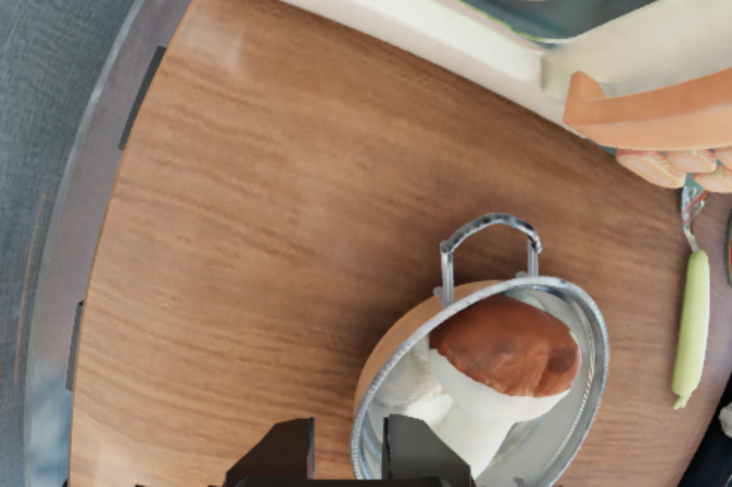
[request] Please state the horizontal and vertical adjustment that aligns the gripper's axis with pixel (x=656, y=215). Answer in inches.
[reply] Aligning the claw with pixel (x=656, y=215) in the gripper's own frame takes 5.9 inches to the right and 2.5 inches up.
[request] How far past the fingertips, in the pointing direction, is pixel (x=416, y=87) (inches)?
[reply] 1.3 inches ahead.
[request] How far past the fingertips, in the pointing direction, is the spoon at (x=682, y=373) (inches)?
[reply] 2.1 inches ahead.
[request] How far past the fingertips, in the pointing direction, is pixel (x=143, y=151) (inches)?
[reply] 0.6 inches ahead.
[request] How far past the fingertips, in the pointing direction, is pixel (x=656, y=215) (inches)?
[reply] 2.2 inches ahead.
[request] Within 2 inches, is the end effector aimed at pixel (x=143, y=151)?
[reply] No
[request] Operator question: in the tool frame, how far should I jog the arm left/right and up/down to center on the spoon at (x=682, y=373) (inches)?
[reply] You'd move 7.3 inches to the right and 1.0 inches down.
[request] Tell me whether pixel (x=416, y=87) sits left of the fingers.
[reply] No
